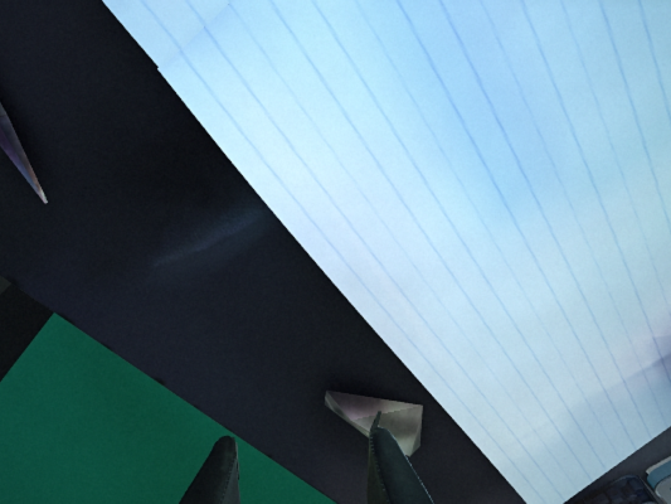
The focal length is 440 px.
Determine the distance from the point at (495,4) to the point at (613,345). Use m. Just the number. 0.121
Depth reading at the point at (405,117) in m? Just the number. 0.108
Tell me the distance from the viewpoint to the point at (307,282). Use m. Just the number. 0.170
What is the distance between the point at (405,117) and the point at (234,93), measured point to point in m? Just the number. 0.041
From where this photo was taken, how far away is the point at (572,353) in m? Just the number. 0.156
Given the point at (495,4) and the point at (599,153), return the one closer to the camera. point at (495,4)
How far does the point at (613,345) lie from the point of view of this shot in m? Just the number. 0.157
Say how far the point at (599,153) is from the point at (307,282). Use m. Just the number. 0.102
